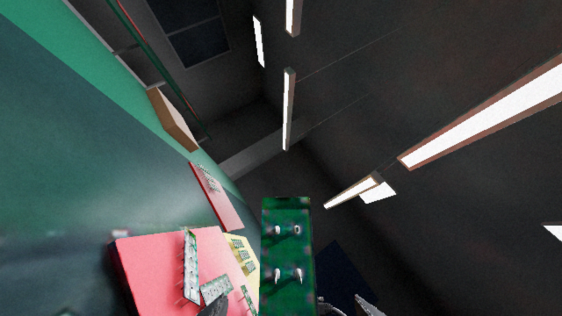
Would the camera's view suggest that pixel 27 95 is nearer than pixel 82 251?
No

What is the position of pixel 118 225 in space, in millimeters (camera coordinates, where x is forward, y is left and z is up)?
(274, 255, -106)

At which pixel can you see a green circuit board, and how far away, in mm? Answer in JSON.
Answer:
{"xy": [247, 294], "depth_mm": 478}

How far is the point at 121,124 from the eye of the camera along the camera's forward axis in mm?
471

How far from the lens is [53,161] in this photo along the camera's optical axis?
0.770 ft

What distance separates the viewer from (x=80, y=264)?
195 mm

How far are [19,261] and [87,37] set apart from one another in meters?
0.81

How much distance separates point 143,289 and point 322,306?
23.7 cm

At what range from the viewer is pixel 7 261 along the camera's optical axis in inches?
5.82

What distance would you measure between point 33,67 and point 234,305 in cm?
63.2

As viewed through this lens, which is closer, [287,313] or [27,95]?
[287,313]

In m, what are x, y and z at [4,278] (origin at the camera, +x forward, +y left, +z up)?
(0.141, 0.224, -0.098)

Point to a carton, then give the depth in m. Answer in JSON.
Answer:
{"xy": [169, 111], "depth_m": 0.856}

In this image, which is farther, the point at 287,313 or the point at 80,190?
the point at 80,190

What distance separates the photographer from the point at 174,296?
10.93 inches

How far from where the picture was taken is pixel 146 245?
0.28m

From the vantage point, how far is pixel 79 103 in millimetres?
358

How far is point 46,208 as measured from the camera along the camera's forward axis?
19.6cm

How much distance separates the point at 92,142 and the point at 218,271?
1.331 ft
